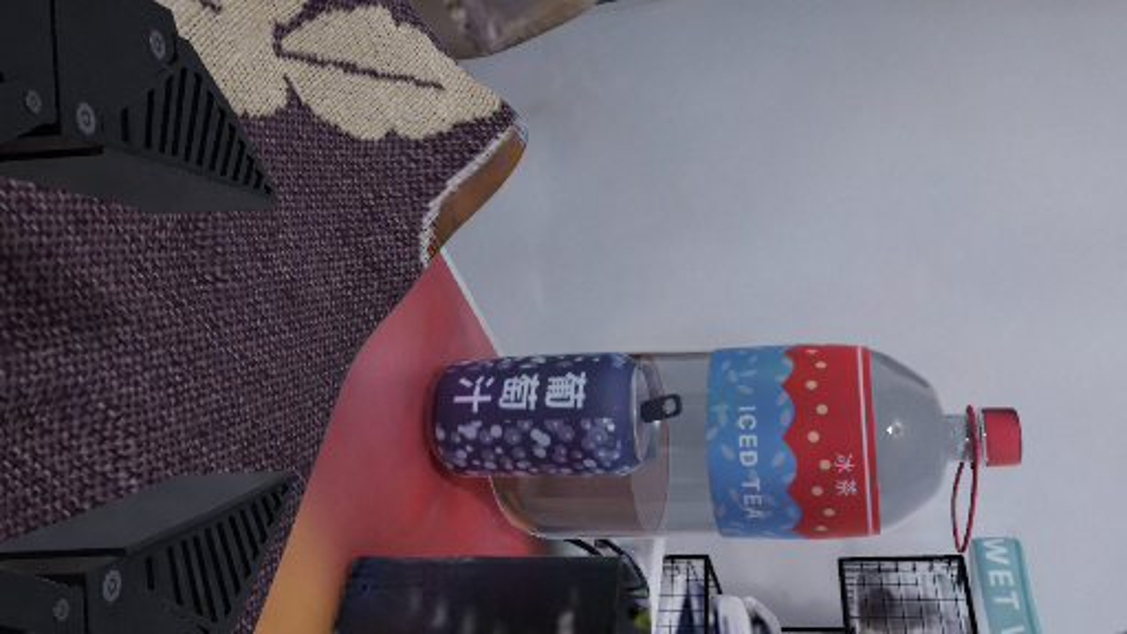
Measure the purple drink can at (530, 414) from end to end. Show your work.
Real span ≈ 13.2 cm
Endpoints: (427, 416), (679, 412)
Span in the image = sqrt((679 - 427)^2 + (416 - 412)^2) = 252 px
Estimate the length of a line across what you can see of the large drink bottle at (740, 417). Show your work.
Real span ≈ 10.6 cm
Endpoints: (735, 536), (743, 348)
Span in the image = sqrt((743 - 735)^2 + (536 - 348)^2) = 188 px
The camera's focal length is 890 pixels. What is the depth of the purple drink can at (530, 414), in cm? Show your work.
Distance from the camera = focal length * real span / span in the image = 890 * 13.2 / 252 = 46.6 cm
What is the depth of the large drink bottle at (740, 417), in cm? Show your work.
Distance from the camera = focal length * real span / span in the image = 890 * 10.6 / 188 = 50.2 cm
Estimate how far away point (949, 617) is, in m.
0.665
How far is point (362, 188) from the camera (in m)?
0.393
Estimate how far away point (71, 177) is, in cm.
15.1
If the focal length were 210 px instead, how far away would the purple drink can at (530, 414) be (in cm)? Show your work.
Distance from the camera = focal length * real span / span in the image = 210 * 13.2 / 252 = 11.0 cm
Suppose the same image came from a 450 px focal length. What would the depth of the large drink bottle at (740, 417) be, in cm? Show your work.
Distance from the camera = focal length * real span / span in the image = 450 * 10.6 / 188 = 25.4 cm
